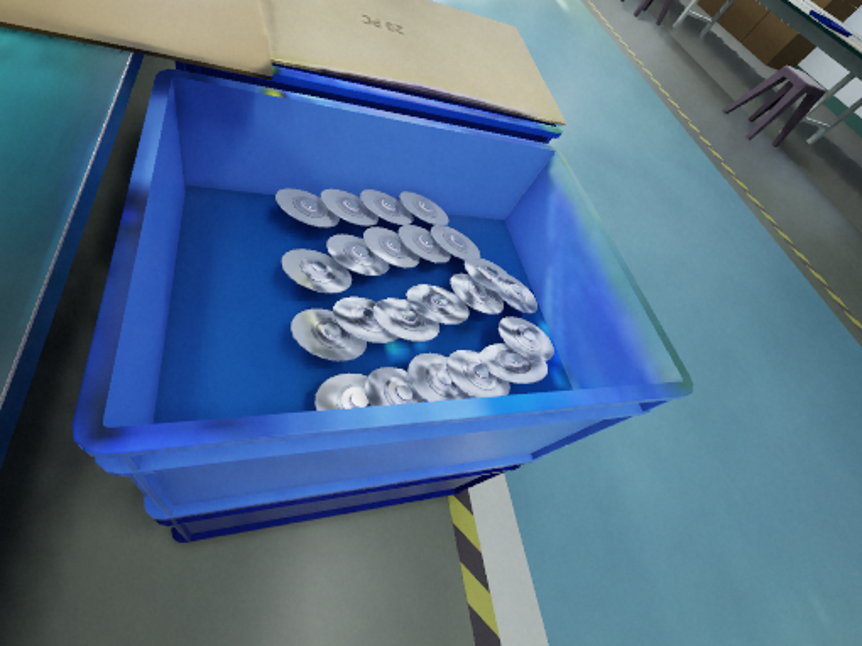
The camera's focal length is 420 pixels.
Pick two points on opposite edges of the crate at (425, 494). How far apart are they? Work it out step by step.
True size ≈ 58.2 cm
Edge pixels: (170, 531), (481, 483)
Apparent size = √((481 - 170)² + (531 - 483)²) = 315 px
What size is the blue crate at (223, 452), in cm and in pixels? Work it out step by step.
True size ≈ 58.6 cm
Edge pixels: (106, 282), (682, 397)
Apparent size = √((682 - 106)² + (397 - 282)²) = 587 px
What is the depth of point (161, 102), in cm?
46.8
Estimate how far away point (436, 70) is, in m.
0.70
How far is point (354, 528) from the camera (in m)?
0.87
